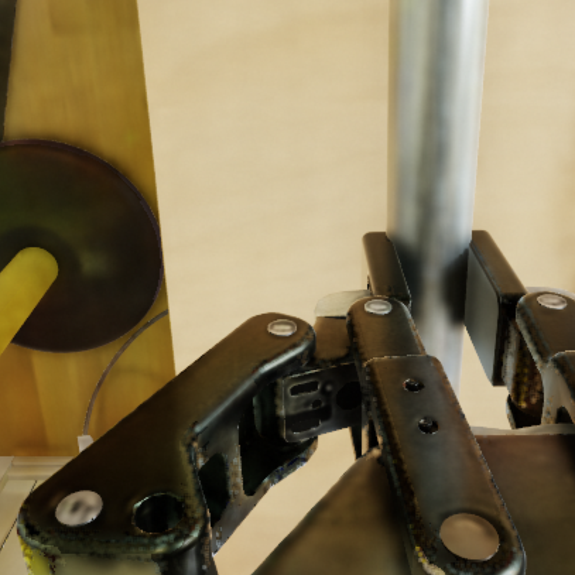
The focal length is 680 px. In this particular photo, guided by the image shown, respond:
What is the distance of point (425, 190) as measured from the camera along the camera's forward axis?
147 millimetres

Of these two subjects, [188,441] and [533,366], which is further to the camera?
[533,366]

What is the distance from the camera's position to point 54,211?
0.969 meters

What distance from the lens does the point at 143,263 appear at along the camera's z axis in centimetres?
102.8

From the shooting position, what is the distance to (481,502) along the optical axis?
78 mm

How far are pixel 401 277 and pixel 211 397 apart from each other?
55 millimetres

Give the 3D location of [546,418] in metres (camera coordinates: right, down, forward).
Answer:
(0.042, 0.021, 0.110)

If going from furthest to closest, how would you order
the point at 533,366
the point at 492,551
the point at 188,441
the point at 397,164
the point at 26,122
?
the point at 26,122 > the point at 397,164 > the point at 533,366 > the point at 188,441 > the point at 492,551

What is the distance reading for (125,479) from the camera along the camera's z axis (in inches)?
3.53

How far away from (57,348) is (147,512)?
1077 mm

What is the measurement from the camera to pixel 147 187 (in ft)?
3.297

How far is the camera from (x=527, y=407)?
0.131 m

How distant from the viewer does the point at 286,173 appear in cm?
21.6

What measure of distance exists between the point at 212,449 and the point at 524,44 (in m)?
0.157

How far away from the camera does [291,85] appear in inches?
8.01

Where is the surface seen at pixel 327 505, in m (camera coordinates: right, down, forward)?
(0.005, 0.027, 0.088)

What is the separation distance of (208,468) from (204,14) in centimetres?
13.8

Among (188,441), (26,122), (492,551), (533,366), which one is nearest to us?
(492,551)

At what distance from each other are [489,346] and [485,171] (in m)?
0.089

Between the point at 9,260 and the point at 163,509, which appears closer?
the point at 163,509

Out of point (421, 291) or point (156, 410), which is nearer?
point (156, 410)

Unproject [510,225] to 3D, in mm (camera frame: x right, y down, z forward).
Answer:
(74, -21, 223)
